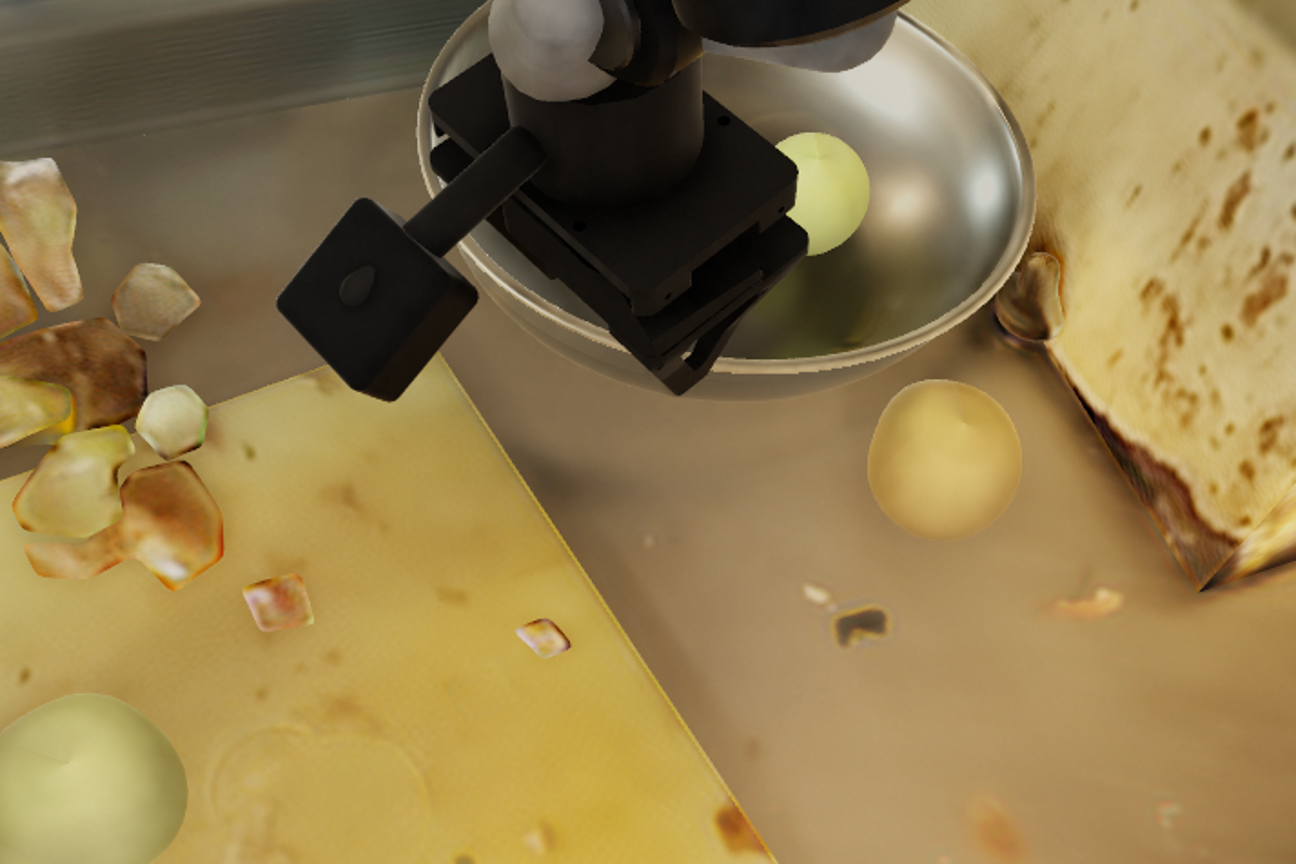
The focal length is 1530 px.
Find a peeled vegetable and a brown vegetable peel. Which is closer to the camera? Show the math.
Peeled vegetable: pixel (98, 805), depth ≈ 46.6 cm
Brown vegetable peel: pixel (166, 540), depth ≈ 57.5 cm
Depths: 46.6 < 57.5
Closer to the camera: peeled vegetable
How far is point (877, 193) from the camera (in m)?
0.733
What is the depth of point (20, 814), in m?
0.463
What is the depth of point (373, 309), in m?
0.417
